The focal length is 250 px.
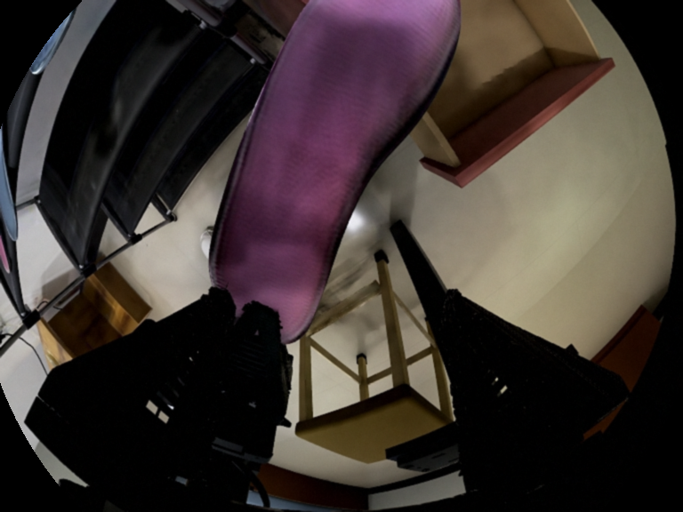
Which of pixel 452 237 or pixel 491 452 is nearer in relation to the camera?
pixel 491 452

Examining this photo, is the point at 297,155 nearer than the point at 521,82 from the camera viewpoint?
Yes

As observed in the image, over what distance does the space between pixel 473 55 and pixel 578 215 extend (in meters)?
0.78

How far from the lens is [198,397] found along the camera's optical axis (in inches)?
2.79

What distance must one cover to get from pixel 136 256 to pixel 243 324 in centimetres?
95.4

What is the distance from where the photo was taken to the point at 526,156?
1.879 feet

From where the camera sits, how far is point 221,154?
598 mm

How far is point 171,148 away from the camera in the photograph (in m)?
0.40

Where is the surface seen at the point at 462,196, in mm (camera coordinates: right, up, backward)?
(344, 170, -641)

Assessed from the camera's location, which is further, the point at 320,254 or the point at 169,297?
the point at 169,297

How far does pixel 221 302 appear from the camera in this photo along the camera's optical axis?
0.09 metres

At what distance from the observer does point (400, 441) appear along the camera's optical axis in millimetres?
420

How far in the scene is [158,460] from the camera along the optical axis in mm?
39

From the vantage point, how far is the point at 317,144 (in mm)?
106

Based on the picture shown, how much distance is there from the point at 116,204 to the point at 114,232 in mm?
396

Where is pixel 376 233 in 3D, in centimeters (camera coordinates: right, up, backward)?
(9.8, 6.3, -69.6)

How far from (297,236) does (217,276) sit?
0.169 feet
